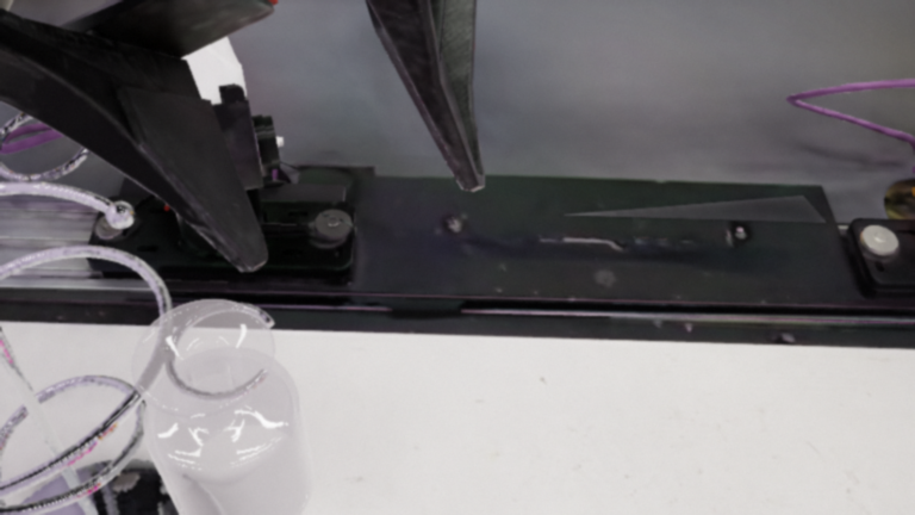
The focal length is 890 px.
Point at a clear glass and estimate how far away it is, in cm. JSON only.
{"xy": [259, 429], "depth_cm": 38.1}
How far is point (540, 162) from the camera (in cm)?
79.2
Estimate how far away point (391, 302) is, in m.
0.694
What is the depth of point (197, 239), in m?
0.659
